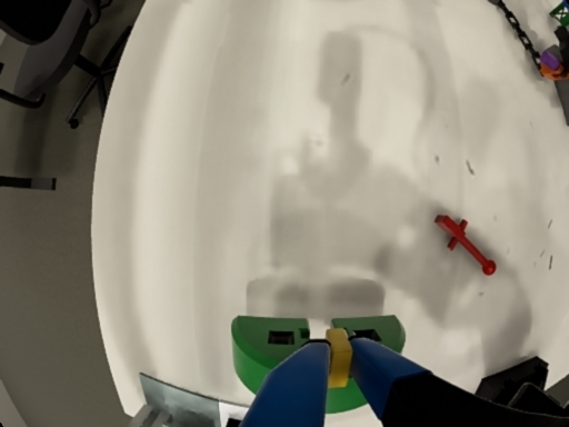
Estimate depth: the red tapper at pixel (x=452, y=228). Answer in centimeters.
12 cm
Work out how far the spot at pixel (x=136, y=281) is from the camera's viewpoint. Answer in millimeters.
149 mm
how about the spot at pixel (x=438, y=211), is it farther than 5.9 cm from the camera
Yes
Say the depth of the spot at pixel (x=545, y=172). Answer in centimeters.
13 cm
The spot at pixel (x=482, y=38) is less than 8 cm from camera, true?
No
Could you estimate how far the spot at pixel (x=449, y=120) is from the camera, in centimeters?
13 cm
